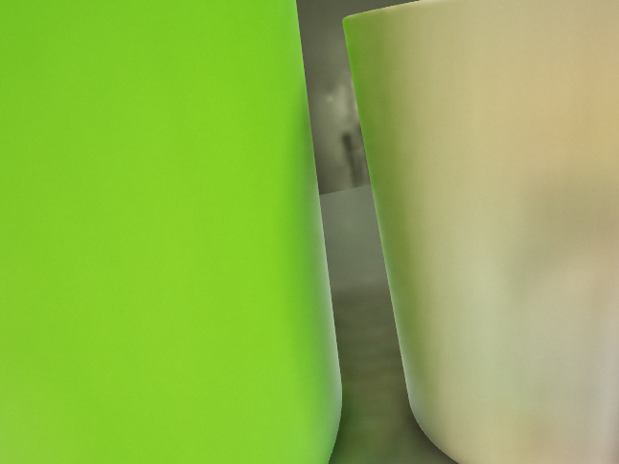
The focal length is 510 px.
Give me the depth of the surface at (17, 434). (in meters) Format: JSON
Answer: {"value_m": 0.090}
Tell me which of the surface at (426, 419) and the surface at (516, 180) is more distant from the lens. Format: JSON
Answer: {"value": "surface at (426, 419)"}
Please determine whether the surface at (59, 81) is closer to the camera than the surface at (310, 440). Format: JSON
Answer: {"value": true}
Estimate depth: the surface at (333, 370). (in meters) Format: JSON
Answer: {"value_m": 0.184}
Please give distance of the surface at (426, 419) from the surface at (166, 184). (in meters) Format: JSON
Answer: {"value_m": 0.124}
